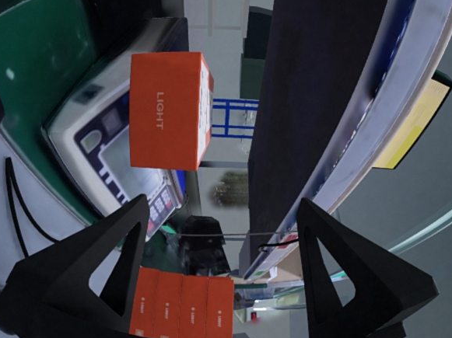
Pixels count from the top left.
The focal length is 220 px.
Fingertip proximity: the black scanner cable seen at (x=9, y=166) or the orange box seen at (x=180, y=116)?
Looking at the black scanner cable seen at (x=9, y=166) and the orange box seen at (x=180, y=116), the one closer to the robot's fingers is the orange box.
how far in front of the tool tip is the spot at (x=99, y=107), along the approach
The forward distance from the fingertips along the tool axis to the spot at (x=99, y=107) is 9.2 cm.
What's the remaining forward stroke to the spot at (x=89, y=60)?
The forward offset of the spot at (x=89, y=60) from the gripper's fingertips along the tool axis is 18.6 cm.
Whether the spot at (x=173, y=329) is to the gripper's right. True or false?
False
For alignment with the spot at (x=89, y=60), what lateral step should the arm take?
The arm's lateral step to align the jaws with the spot at (x=89, y=60) is 18.2 cm to the left.
How much do the fingers need to go left or right to get in line with the spot at (x=99, y=107)?
Measured sideways from the fingers, the position of the spot at (x=99, y=107) is 11.6 cm to the left.
remaining TCP advance to the spot at (x=173, y=329)?
The axial distance from the jaws to the spot at (x=173, y=329) is 2.9 cm.
